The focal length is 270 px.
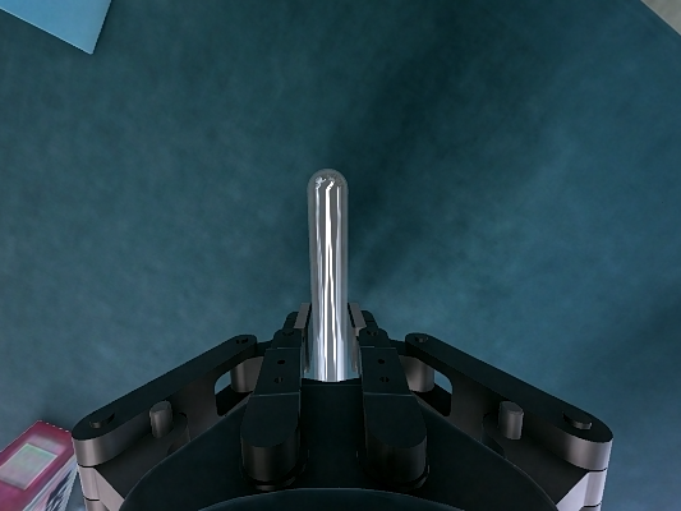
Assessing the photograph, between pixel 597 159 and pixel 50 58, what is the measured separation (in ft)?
1.021

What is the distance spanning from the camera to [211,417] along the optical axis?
86 millimetres

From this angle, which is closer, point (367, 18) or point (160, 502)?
point (160, 502)

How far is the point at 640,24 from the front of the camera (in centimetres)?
14.7

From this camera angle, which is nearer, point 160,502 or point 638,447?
point 160,502

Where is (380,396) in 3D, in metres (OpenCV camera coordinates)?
(0.009, 0.034, 0.064)

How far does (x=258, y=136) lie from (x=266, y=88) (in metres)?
0.025

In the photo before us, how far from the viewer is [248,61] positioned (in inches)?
5.48

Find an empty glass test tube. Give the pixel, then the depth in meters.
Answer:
(322, 259), 0.130 meters

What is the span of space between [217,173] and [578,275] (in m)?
0.238

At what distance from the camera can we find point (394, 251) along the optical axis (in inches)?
6.89

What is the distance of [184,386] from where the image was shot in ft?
0.251

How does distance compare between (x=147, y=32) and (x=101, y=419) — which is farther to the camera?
(x=147, y=32)

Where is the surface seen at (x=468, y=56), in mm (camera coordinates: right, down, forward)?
(65, -104, 146)

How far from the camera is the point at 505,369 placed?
0.678ft

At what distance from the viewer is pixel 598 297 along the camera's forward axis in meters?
0.192

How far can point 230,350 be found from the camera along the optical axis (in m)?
0.097

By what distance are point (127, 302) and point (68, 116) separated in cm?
11.9
